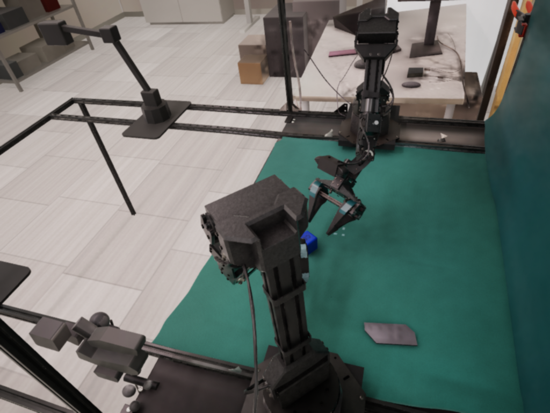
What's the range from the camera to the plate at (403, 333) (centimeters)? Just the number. 76.7
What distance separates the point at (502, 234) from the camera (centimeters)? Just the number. 92.5
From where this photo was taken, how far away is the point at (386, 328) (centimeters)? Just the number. 77.9
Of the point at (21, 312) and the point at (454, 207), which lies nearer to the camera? point at (21, 312)
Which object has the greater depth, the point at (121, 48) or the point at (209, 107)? point at (209, 107)
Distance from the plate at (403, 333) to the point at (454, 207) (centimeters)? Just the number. 43.0
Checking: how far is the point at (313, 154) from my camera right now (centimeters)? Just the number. 128.3
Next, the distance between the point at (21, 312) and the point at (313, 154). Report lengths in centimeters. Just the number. 93.6
